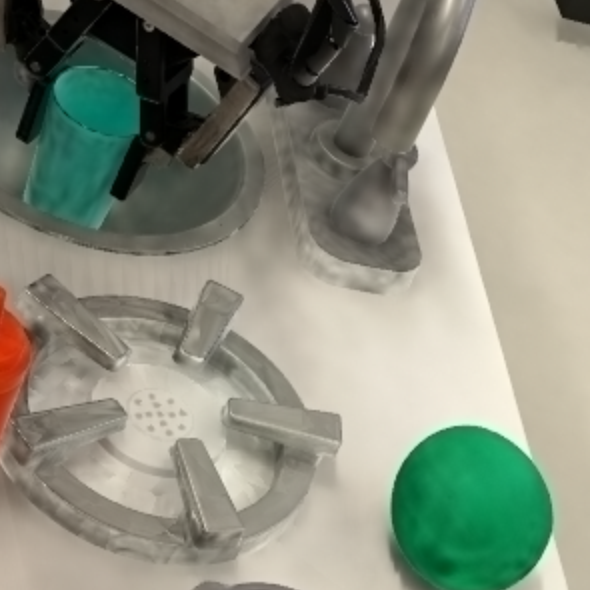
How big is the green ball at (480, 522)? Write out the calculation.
True size ≈ 6.7 cm
Endpoints: (410, 452), (529, 571)
Apparent size = √((529 − 410)² + (571 − 452)²) = 168 px
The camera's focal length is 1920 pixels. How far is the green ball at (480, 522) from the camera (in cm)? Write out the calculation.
Distance = focal length × true size ÷ apparent size = 1920 × 6.7 ÷ 168 = 76.6 cm
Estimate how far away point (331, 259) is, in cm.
87.0
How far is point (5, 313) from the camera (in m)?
0.641
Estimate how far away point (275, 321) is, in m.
0.843
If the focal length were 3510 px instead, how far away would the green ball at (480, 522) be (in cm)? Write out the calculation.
Distance = focal length × true size ÷ apparent size = 3510 × 6.7 ÷ 168 = 140.0 cm
